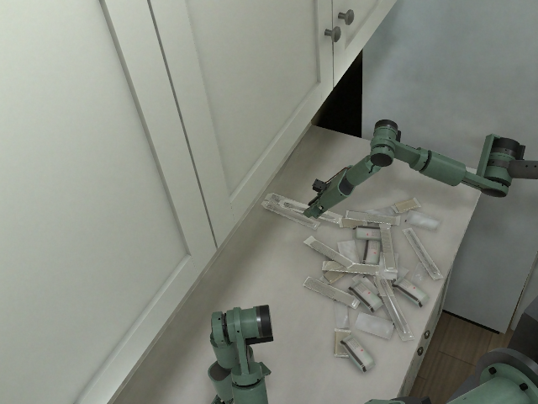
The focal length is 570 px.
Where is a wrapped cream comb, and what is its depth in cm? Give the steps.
Position in the image: (357, 268)
Opposite edges: (322, 264), (379, 270)
Size in the image = √((379 − 322)² + (270 − 264)²) = 57 px
Physical size ≈ 15.1 cm
Distance from the camera = focal length × physical size / size in the image = 570 × 15.1 / 57 = 151.0 cm
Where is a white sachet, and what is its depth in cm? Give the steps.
Position in the image: (381, 324)
Opposite edges: (357, 319), (392, 331)
Size in the image = √((392 − 357)² + (331 − 319)²) = 37 px
Physical size ≈ 9.2 cm
Distance from the camera = focal length × physical size / size in the image = 570 × 9.2 / 37 = 141.7 cm
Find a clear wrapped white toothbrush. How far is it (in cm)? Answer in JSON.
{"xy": [285, 203], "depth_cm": 165.0}
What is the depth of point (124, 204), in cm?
68.1
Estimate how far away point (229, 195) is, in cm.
91.7
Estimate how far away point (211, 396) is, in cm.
136.1
